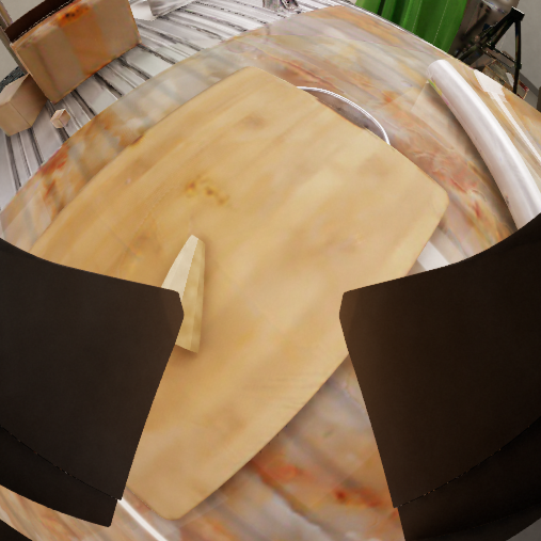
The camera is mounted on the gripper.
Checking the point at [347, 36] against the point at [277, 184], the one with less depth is the point at [277, 184].
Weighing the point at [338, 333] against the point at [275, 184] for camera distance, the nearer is the point at [338, 333].
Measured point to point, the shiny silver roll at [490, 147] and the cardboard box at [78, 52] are 19.7 inches apart.
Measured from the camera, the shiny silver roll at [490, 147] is 7.9 inches away.
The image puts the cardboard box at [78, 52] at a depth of 8.6 inches.
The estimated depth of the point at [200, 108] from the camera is 8.4 inches.
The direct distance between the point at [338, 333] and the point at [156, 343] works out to 4.7 inches.
